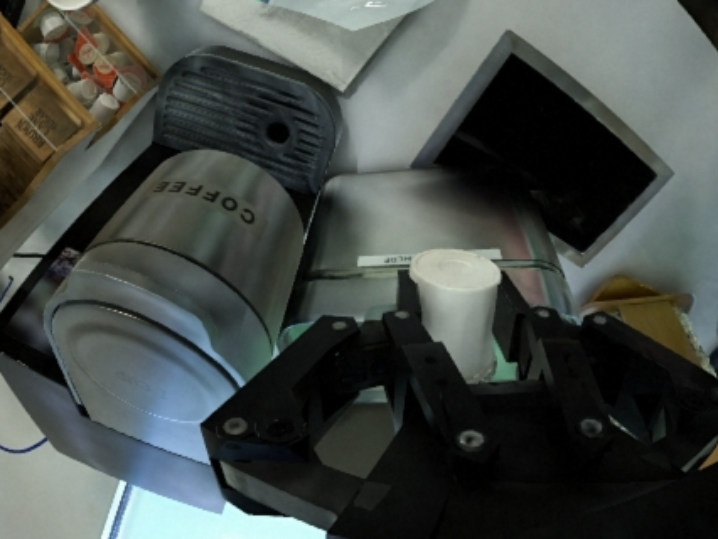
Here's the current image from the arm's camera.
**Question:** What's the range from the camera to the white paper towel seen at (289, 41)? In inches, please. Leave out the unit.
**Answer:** 14.2

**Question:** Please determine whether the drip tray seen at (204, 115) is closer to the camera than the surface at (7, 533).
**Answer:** Yes

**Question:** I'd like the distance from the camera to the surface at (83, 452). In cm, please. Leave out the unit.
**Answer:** 30.9

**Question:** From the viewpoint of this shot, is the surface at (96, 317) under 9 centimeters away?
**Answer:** No

